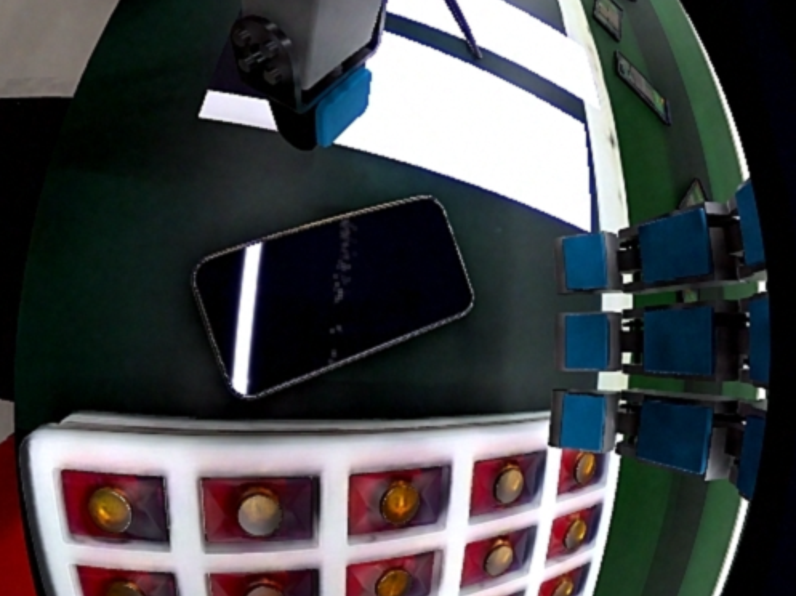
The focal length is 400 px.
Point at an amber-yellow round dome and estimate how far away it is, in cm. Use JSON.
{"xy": [95, 513], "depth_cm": 14.1}
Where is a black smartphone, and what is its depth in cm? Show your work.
Position in the image: (345, 300)
Edges: (311, 224), (355, 358)
Size in the image = sqrt((355 - 311)^2 + (358 - 224)^2) = 141 px
Real size ≈ 7.7 cm
Distance from the camera = focal length * real size / size in the image = 400 * 7.7 / 141 = 21.8 cm
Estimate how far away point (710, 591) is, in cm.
43.5
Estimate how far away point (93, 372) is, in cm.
18.4
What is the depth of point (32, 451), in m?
0.133
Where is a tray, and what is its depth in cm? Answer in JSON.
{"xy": [452, 420], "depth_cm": 23.8}
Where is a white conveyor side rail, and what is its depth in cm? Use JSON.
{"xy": [609, 204], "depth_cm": 30.9}
